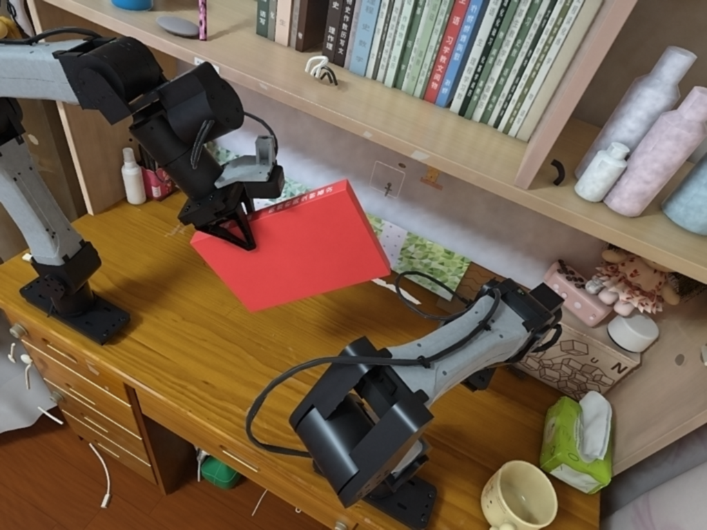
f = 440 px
Of the white spray bottle at (136, 177) and the book at (335, 231), the more remote from the camera is the white spray bottle.
Looking at pixel (56, 212) and pixel (4, 485), what sits nearer the lens is pixel (56, 212).
Between pixel (501, 419) and pixel (159, 523), the one more in the foreground is pixel (501, 419).
distance from the white spray bottle at (136, 177) to the book at (335, 231) is roughly 25.8 inches
Going straight from pixel (159, 523) to pixel (485, 39) covers 56.1 inches.
The distance between the lens and pixel (485, 39) is 23.0 inches.
